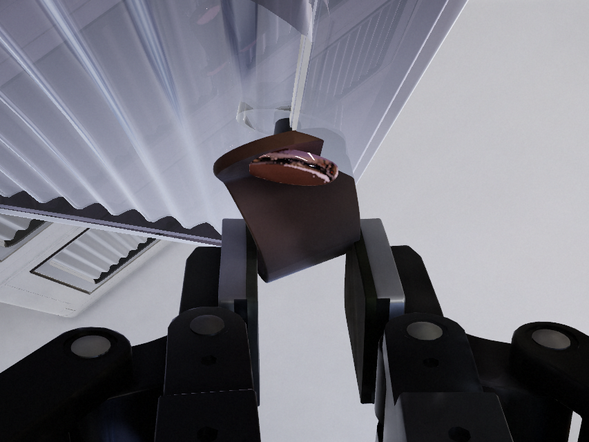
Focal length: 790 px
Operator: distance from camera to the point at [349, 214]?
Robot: Around 139 millimeters.
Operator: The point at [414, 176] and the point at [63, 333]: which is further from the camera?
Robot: My answer is the point at [414, 176].
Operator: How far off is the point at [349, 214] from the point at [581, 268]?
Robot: Close to 772 millimeters.
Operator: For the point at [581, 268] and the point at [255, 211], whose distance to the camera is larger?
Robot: My answer is the point at [581, 268].
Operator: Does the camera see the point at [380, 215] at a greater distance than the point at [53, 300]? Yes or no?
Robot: Yes.
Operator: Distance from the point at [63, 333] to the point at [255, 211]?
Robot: 36 millimeters or so.
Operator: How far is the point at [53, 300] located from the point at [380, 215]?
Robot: roughly 353 millimeters
